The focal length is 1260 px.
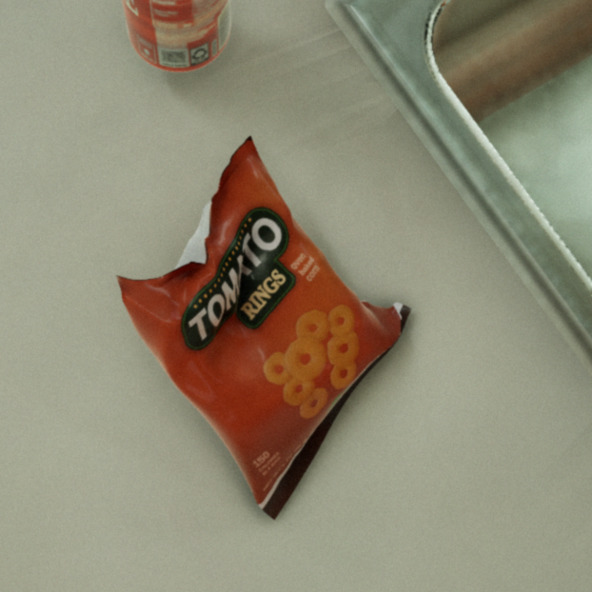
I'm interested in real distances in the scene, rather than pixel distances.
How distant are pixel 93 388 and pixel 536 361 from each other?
0.778ft

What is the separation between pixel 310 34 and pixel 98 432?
26.0cm

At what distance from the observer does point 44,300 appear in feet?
2.205

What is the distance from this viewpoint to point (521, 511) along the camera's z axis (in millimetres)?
653

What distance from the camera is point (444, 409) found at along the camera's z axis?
26.25 inches

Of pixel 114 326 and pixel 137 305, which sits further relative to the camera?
pixel 114 326

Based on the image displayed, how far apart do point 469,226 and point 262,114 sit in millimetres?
133

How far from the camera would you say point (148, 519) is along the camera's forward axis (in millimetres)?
641

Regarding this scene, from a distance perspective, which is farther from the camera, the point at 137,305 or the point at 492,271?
the point at 492,271

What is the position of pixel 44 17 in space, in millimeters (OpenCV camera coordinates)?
(-145, -160, 721)

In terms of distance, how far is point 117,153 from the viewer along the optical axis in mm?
699

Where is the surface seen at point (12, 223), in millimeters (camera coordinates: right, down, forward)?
(-154, -40, 684)

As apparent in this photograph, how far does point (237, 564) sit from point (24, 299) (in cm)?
18.1

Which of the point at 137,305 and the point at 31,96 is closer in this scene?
the point at 137,305

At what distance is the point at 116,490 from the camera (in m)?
0.645

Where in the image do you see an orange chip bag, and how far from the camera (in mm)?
[254, 358], 618 mm

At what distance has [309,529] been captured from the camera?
64.5cm

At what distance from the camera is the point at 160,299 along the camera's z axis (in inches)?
23.48
